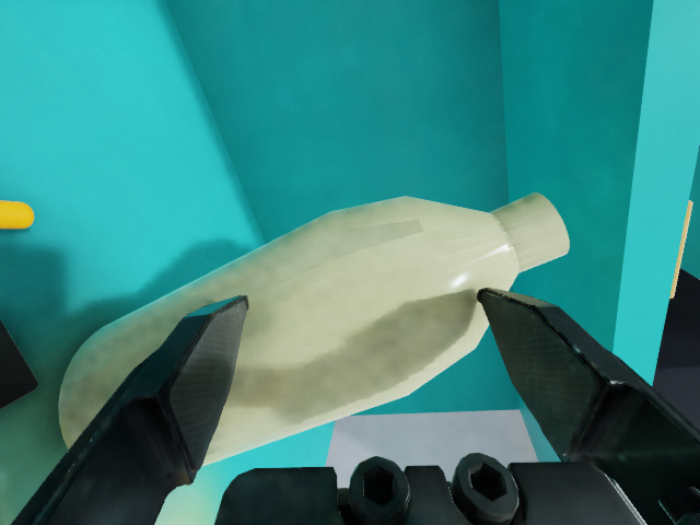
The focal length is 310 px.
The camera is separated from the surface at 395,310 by 11 centimetres.
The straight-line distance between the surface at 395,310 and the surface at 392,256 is 2 centimetres.
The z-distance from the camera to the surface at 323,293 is 11 centimetres.
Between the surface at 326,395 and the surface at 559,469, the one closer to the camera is the surface at 559,469.
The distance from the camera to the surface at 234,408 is 12 centimetres.
